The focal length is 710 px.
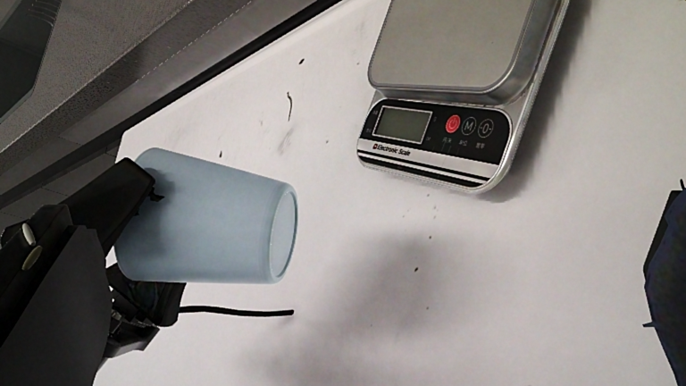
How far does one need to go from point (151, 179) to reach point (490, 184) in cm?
18.6

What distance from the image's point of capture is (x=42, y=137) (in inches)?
44.35

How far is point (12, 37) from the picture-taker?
5.989 ft

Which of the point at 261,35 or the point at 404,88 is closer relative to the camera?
the point at 404,88

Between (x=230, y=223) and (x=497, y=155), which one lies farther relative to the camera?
(x=497, y=155)

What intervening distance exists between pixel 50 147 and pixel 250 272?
987 mm

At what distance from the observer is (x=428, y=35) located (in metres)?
0.460

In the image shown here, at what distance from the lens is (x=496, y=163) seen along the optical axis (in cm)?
40.0

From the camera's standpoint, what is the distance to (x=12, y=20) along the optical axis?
1738 mm

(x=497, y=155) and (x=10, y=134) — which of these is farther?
(x=10, y=134)

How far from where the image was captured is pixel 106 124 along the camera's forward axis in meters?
1.080

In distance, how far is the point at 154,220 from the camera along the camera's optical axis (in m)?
0.362

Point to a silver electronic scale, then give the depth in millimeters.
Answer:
(443, 53), 443 millimeters

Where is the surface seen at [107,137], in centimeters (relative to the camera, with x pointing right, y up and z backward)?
(-39.1, 9.3, -117.6)

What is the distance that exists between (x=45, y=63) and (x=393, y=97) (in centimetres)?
86.6

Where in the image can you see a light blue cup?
(247, 215)

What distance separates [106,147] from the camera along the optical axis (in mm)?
1218

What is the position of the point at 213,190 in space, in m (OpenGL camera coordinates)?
(-0.067, 0.001, -0.366)

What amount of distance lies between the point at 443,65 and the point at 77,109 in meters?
0.702
